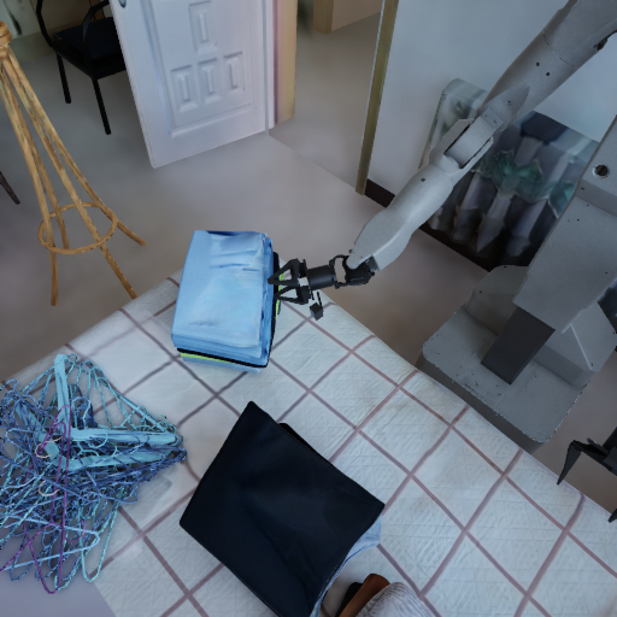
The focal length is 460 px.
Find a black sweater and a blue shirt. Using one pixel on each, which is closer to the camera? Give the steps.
Black sweater: at (277, 491), depth ≈ 87.7 cm
Blue shirt: at (241, 366), depth ≈ 125.9 cm
Compare the depths: 87.7 < 125.9
Closer to the camera: black sweater
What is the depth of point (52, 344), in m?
1.89
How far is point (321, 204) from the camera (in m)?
2.51
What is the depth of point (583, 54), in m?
0.93
